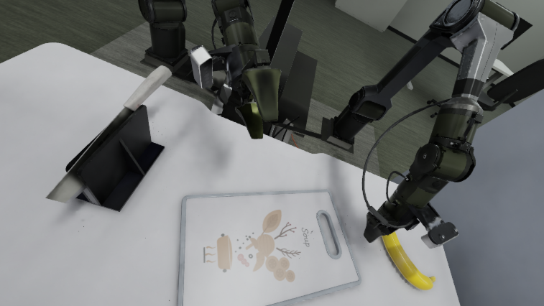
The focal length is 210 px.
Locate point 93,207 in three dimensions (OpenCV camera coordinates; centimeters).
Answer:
(-31.3, 9.6, 39.0)

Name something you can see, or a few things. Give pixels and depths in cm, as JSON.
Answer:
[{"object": "yellow banana", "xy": [427, 281], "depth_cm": 48.8}, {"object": "black knife stand", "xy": [138, 152], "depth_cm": 44.7}, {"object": "white cutting board", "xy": [287, 243], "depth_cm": 45.5}]

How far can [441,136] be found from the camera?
0.34m

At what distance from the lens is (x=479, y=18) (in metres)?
0.32

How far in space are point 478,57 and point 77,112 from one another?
766 mm

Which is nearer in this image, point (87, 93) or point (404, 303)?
point (404, 303)

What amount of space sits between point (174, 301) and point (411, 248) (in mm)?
576

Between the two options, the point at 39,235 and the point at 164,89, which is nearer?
the point at 39,235

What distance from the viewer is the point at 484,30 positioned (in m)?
0.32

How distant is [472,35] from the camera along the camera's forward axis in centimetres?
33.0

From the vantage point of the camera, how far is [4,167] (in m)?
0.38

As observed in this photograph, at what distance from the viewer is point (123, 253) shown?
367mm

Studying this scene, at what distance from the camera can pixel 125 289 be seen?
1.126 feet

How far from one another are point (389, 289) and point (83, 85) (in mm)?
853

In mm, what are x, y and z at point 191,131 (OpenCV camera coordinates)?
(-201, -52, 547)

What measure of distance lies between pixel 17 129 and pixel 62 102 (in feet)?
0.30

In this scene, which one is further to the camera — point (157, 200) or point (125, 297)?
point (157, 200)

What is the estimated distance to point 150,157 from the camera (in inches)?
18.41
